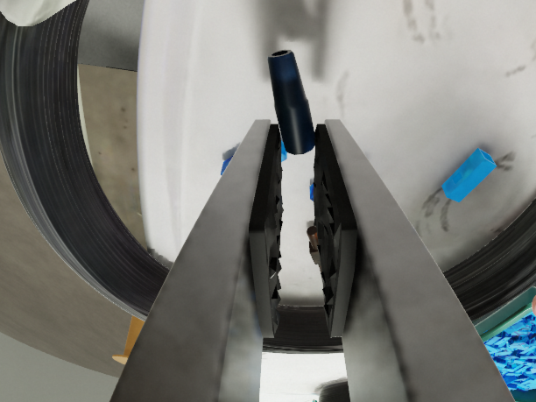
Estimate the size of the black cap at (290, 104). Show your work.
Real span ≈ 2.5 cm
Edges: (277, 50), (303, 154)
Apparent span = √((303 − 277)² + (154 − 50)²) = 107 px
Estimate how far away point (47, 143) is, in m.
0.082
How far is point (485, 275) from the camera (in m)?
0.169
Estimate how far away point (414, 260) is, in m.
0.031
